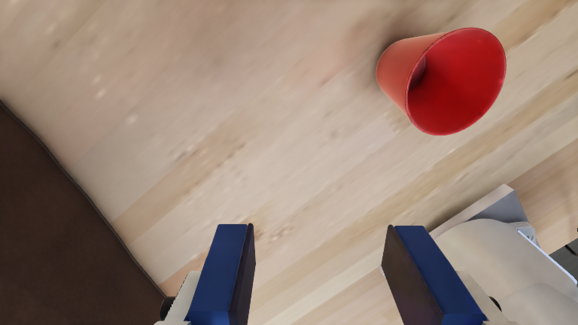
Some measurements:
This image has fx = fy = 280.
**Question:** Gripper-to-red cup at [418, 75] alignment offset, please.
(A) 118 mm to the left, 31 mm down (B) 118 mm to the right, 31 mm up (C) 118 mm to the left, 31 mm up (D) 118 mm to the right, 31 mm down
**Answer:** (B) 118 mm to the right, 31 mm up

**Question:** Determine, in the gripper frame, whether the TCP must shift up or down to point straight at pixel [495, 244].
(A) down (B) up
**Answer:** (A) down

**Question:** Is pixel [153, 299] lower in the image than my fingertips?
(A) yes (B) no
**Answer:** (A) yes

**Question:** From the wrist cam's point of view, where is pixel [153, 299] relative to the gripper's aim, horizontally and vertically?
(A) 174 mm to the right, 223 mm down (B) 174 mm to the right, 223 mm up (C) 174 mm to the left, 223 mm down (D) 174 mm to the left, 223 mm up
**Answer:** (C) 174 mm to the left, 223 mm down

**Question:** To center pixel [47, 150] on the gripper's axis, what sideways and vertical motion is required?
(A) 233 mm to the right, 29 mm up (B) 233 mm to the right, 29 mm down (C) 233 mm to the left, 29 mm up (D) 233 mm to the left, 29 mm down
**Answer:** (D) 233 mm to the left, 29 mm down

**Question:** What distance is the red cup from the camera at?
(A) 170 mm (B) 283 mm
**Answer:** (B) 283 mm

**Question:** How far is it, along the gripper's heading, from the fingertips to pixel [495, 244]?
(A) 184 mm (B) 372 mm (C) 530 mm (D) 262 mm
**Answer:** (A) 184 mm

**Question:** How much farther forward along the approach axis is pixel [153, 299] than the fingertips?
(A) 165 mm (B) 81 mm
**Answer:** (A) 165 mm

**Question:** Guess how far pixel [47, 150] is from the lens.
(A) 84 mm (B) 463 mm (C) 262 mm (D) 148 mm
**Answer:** (C) 262 mm

